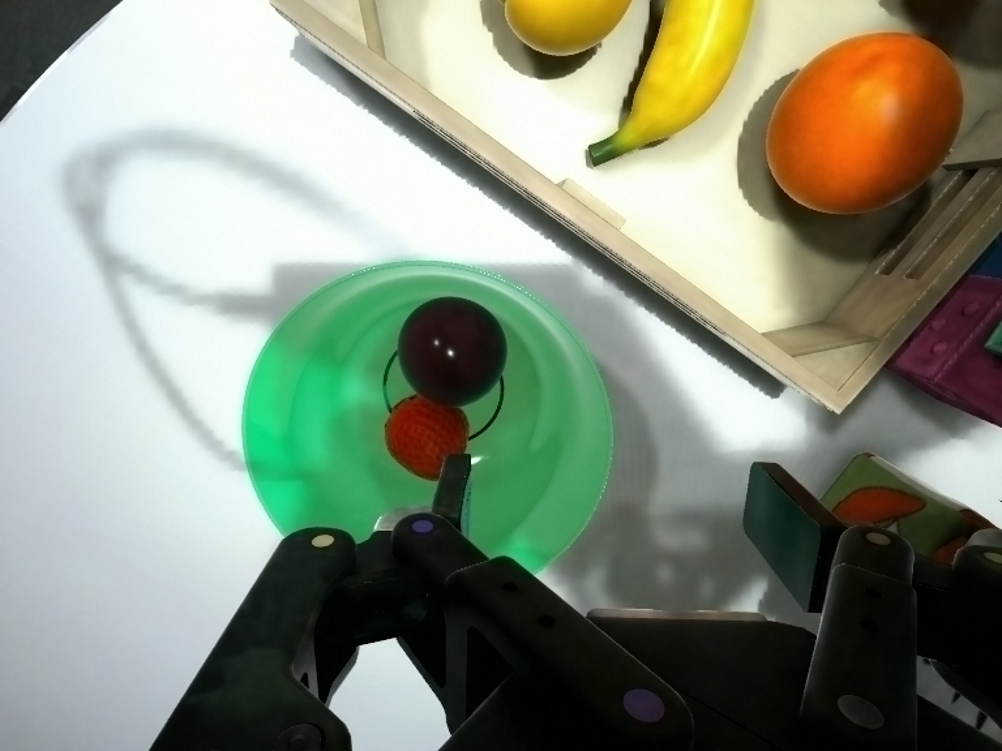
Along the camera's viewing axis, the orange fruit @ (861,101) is 217 mm out.
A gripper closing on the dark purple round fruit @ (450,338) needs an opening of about 51 mm.
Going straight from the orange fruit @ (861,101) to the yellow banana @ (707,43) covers 63 mm.
